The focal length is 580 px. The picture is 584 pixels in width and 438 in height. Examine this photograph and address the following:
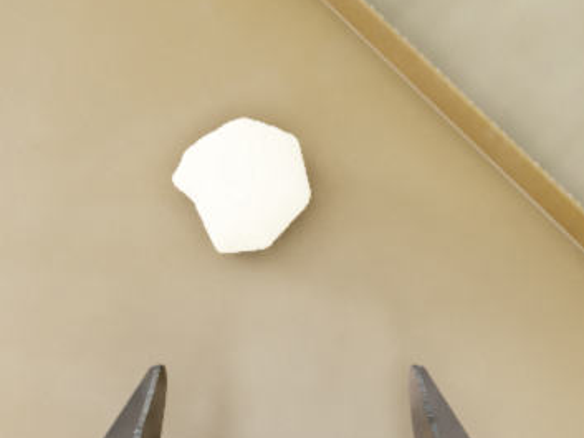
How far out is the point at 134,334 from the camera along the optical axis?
0.599 ft

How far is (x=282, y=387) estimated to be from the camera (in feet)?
0.58

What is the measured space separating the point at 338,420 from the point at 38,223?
117 mm

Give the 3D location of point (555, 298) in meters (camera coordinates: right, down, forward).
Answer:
(0.084, 0.026, 0.184)

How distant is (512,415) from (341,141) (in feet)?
0.34

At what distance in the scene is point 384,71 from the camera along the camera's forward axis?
0.676 ft

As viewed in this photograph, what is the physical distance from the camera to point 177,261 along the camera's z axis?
18.9cm

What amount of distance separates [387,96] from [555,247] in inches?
2.91

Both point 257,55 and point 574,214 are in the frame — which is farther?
point 257,55

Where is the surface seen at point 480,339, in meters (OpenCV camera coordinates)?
(0.060, 0.039, 0.180)

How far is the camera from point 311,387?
17.7 centimetres

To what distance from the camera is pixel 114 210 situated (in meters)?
0.19

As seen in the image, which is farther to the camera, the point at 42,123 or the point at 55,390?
the point at 42,123

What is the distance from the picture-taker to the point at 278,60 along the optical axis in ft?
0.68

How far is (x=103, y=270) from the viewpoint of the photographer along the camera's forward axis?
0.19m

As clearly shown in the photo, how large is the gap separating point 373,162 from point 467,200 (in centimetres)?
3.3
